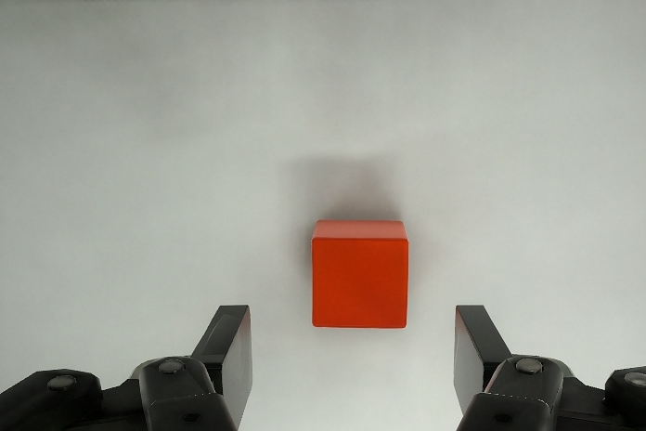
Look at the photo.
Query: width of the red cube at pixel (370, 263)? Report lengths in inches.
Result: 1.2 inches.
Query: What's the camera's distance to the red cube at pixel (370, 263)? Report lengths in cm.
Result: 21.6 centimetres.
